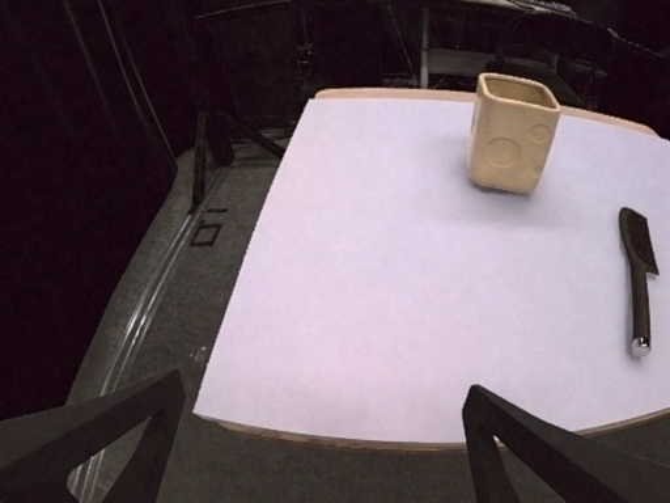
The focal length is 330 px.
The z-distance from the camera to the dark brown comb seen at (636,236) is 26.3 centimetres.
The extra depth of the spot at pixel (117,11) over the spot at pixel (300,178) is 49.0 centimetres.
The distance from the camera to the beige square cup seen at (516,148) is 28.2 centimetres.
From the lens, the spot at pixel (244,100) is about 154.4 centimetres away.
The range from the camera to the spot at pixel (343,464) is 68.8 centimetres.
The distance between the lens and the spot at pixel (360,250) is 29.5 centimetres.
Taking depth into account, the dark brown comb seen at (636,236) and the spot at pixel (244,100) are 170.1 centimetres apart.
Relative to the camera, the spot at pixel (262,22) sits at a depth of 120.7 centimetres.
